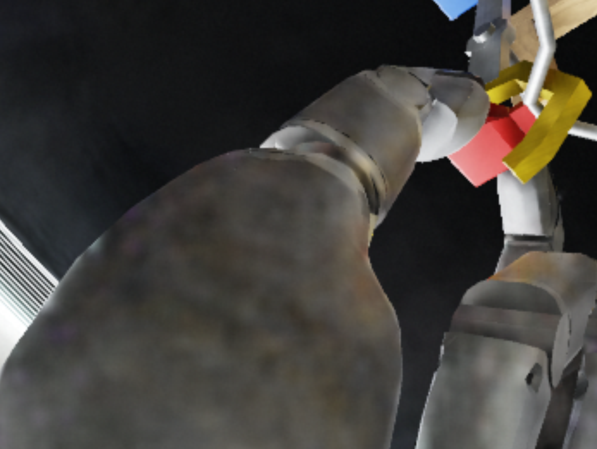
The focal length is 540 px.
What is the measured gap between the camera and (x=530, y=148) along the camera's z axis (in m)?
0.10

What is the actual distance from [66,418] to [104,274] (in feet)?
0.05

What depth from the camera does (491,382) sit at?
0.192ft

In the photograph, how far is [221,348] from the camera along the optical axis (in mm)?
46

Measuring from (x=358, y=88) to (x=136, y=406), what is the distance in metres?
0.07

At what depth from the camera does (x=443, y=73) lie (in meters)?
0.11

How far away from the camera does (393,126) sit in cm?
8.9

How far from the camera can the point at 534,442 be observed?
0.196 ft

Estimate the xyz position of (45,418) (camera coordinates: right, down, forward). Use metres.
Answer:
(-0.022, 0.016, 0.041)

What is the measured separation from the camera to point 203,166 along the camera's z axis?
2.73 inches

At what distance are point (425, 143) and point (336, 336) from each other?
0.07m

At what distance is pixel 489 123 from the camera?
4.69 inches

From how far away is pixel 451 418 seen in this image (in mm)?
60

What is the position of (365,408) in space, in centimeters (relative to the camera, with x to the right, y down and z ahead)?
(0.6, 1.7, 4.8)

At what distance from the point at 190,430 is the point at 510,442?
36 millimetres

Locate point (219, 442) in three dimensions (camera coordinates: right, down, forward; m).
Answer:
(-0.007, 0.018, 0.042)
